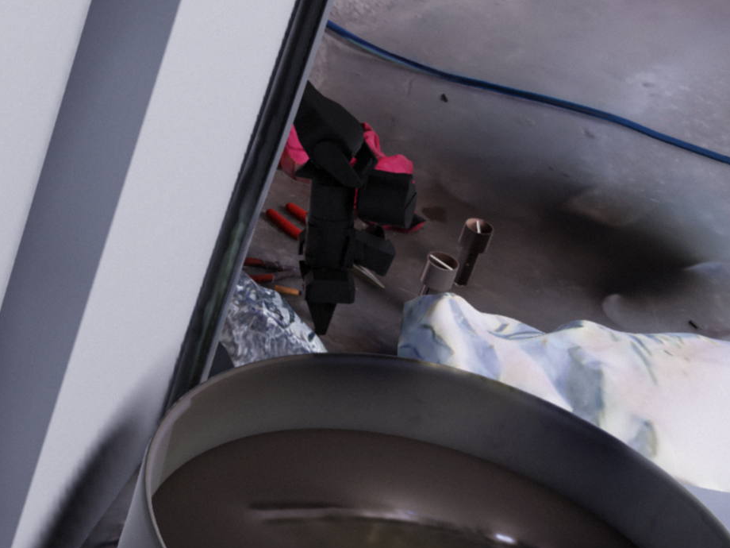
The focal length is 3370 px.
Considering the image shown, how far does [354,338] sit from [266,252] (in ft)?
0.65

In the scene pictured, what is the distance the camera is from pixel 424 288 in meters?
4.35

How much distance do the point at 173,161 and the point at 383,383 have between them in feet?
1.81

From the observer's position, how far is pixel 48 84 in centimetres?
297.2

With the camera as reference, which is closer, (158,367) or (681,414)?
(158,367)

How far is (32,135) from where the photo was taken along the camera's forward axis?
3.00 meters

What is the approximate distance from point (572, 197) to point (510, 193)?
101 millimetres

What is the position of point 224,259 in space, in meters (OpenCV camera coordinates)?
(-0.155, -0.016, 3.716)

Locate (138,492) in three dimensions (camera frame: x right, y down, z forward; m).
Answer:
(-0.227, 0.219, 3.375)

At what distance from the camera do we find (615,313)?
454.9cm

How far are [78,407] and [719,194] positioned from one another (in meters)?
1.83

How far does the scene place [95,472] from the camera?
356.6 centimetres

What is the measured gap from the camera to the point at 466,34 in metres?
5.12

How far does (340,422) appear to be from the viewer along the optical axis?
372.1 centimetres

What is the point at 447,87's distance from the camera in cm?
496.1

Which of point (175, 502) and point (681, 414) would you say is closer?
point (175, 502)

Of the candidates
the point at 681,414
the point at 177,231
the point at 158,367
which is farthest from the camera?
the point at 681,414
